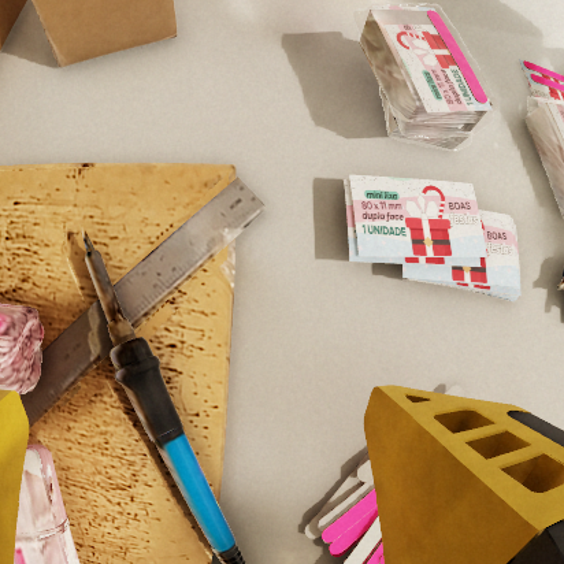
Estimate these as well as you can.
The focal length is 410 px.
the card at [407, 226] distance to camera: 23 centimeters
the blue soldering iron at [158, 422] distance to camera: 19 centimeters
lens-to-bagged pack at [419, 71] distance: 21 centimeters
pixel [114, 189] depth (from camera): 23 centimeters
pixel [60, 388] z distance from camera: 19 centimeters
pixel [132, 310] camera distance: 21 centimeters
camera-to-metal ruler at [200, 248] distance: 23 centimeters
